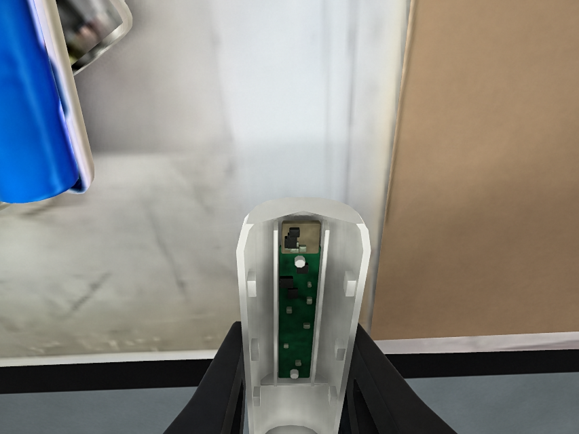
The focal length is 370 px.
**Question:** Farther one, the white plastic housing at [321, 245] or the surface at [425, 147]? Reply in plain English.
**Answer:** The surface at [425, 147] is the farther one.

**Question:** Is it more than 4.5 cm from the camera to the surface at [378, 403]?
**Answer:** yes

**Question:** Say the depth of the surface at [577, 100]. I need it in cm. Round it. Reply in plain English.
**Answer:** 11 cm or so.

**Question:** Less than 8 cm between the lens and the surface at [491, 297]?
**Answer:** no

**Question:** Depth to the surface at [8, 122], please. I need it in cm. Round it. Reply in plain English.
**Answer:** The surface at [8, 122] sits about 8 cm away.

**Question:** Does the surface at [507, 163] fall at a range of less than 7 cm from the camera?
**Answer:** no

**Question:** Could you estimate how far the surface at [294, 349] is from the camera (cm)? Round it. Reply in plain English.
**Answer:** 11 cm, roughly.

